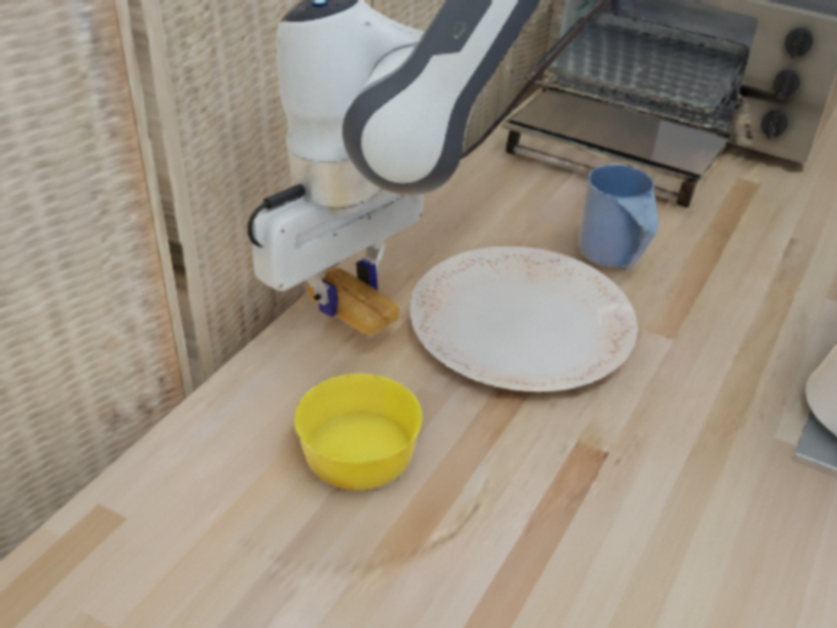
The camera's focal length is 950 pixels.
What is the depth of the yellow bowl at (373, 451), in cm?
87.3
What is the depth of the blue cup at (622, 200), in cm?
116.4
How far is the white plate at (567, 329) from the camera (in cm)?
105.5
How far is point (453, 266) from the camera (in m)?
1.115
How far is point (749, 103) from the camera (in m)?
1.346
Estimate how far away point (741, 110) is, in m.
1.355
